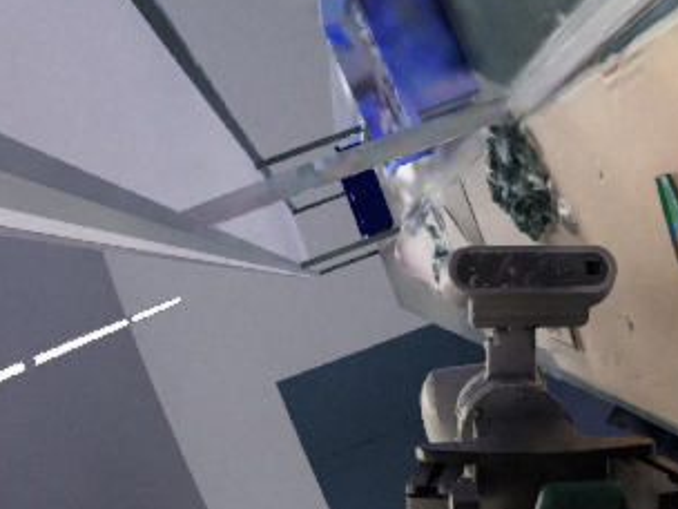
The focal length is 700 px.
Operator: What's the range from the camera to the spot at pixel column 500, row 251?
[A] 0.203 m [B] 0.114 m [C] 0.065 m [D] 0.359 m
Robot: [D] 0.359 m
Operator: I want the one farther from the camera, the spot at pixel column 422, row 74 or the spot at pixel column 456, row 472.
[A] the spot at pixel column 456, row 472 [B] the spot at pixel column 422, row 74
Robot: [B] the spot at pixel column 422, row 74
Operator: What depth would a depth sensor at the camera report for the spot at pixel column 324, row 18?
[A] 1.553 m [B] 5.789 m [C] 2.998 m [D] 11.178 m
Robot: [A] 1.553 m
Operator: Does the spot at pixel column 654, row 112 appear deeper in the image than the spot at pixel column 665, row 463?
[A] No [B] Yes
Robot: [B] Yes
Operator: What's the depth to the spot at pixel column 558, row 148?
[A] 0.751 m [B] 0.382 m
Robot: [A] 0.751 m
